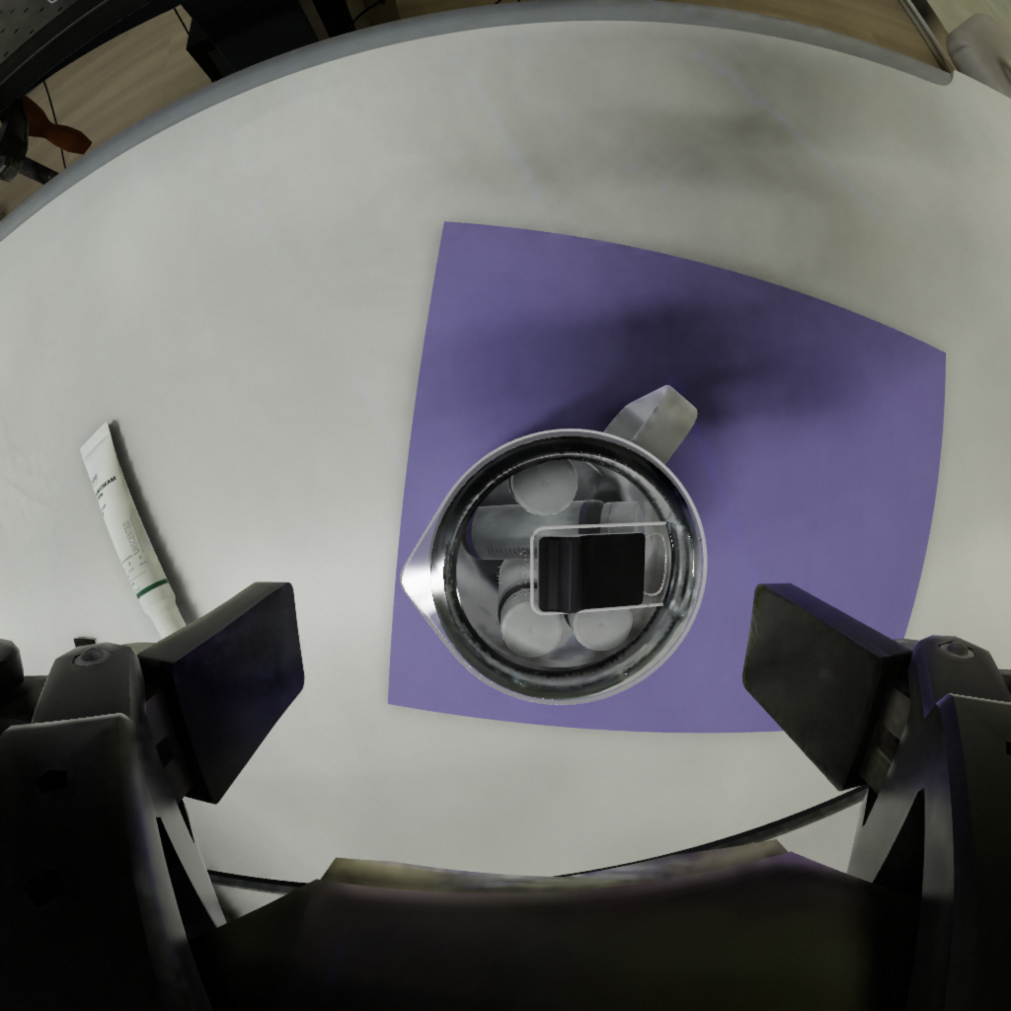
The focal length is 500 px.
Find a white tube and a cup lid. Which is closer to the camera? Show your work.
White tube: pixel (128, 518), depth: about 23.4 cm
Cup lid: pixel (531, 540), depth: about 14.9 cm
Depths: 14.9 < 23.4
Closer: cup lid
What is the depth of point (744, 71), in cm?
21.0
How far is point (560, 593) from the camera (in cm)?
14.9
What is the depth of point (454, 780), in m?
0.269
